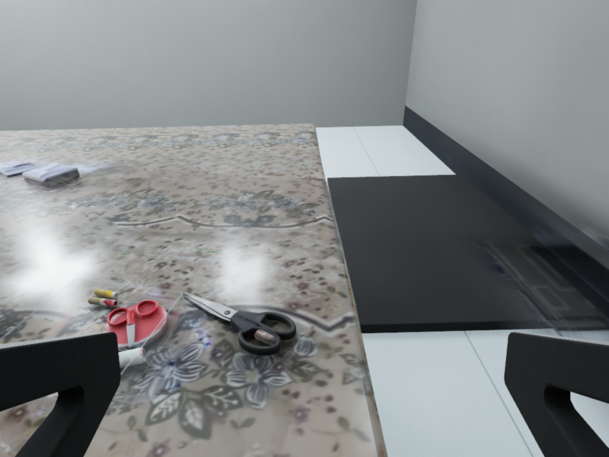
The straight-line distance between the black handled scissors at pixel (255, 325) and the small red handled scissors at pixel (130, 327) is 9.5 cm.
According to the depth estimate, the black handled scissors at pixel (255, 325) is 27.2 cm from the camera.
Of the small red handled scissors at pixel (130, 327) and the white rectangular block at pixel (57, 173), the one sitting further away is the white rectangular block.
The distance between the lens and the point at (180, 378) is 24.3 cm.
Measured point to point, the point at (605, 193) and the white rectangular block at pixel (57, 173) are 160.6 cm apart.
